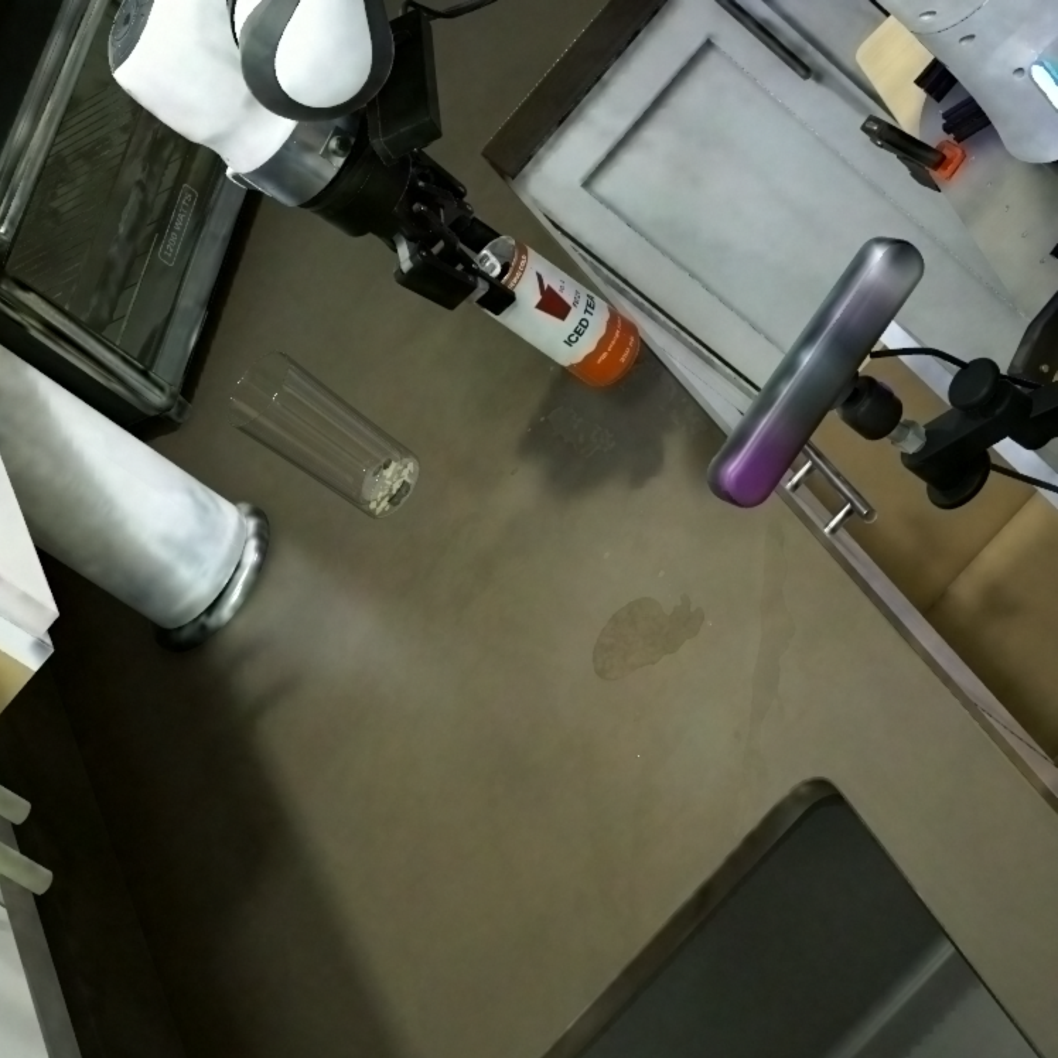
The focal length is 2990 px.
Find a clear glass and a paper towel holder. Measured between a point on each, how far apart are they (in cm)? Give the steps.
Clear glass: at (354, 460), depth: about 245.0 cm
Paper towel holder: at (201, 627), depth: about 261.0 cm
Offset across the image: about 19.3 cm
Depth offset = 261.0 - 245.0 = 16.0 cm
Straight-line distance = sqrt(offset across the image^2 + depth offset^2) = sqrt(19.3^2 + 16.0^2) = 25.1 cm
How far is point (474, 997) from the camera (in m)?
2.060
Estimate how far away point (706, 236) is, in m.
2.829
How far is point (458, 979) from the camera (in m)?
2.085
